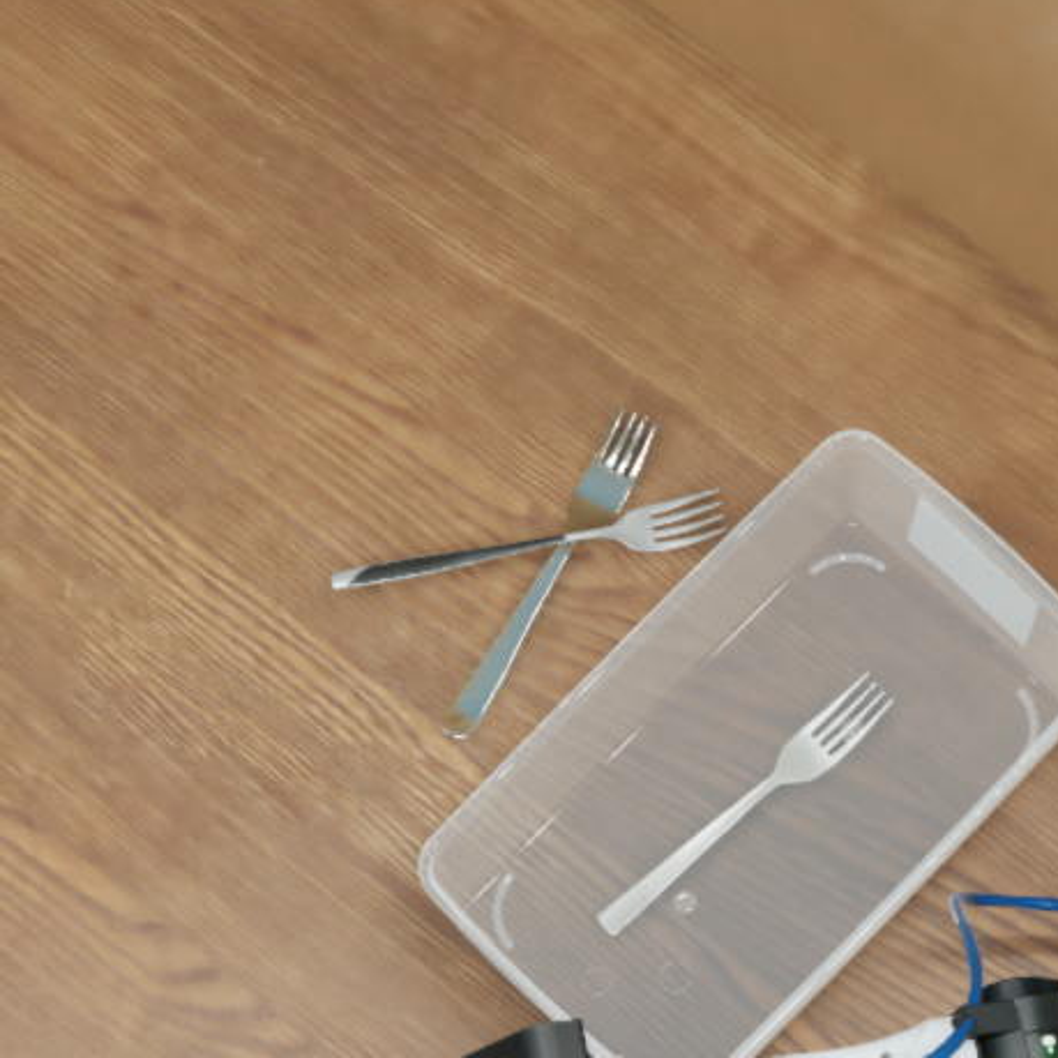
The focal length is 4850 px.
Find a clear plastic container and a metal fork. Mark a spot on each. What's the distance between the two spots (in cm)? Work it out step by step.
Clear plastic container: at (607, 766), depth ~ 240.5 cm
Metal fork: at (625, 531), depth ~ 244.3 cm
Offset in the image plane ~ 11.7 cm
Depth offset = 244.3 - 240.5 = 3.8 cm
Straight-line distance = sqrt(offset in the image plane**2 + depth offset**2) = sqrt(11.7**2 + 3.8**2) = 12.3 cm
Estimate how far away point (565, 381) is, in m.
2.47
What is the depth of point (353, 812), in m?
2.40
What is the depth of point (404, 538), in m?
2.45
